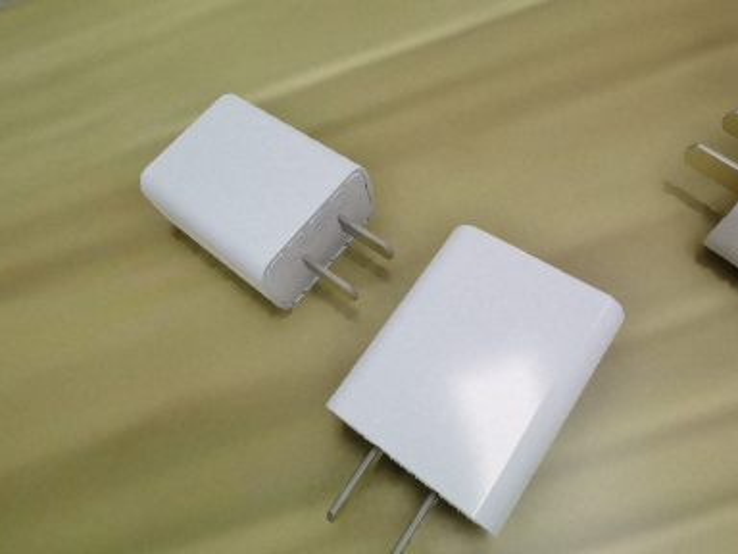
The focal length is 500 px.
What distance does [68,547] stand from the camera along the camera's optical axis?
10.7cm

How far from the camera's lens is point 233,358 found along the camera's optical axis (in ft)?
0.395

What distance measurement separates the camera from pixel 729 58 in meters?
0.136

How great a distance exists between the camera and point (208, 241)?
0.113m

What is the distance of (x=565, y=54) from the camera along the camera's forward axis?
145 millimetres

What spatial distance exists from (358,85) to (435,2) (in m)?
0.041

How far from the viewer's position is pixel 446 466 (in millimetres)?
82

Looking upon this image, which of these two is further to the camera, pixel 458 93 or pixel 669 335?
pixel 458 93

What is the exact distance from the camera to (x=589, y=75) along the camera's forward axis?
141mm

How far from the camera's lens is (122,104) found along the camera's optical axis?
6.56 inches

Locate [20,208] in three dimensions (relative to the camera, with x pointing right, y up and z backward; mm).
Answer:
(-110, 22, -153)

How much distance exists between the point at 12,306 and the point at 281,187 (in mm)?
90

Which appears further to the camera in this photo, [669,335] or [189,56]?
[189,56]

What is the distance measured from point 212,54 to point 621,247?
14.3 centimetres

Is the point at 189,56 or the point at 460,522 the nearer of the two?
the point at 460,522

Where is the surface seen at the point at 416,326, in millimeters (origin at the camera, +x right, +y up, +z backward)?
(9, -9, -93)

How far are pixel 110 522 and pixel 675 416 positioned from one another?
0.398 feet
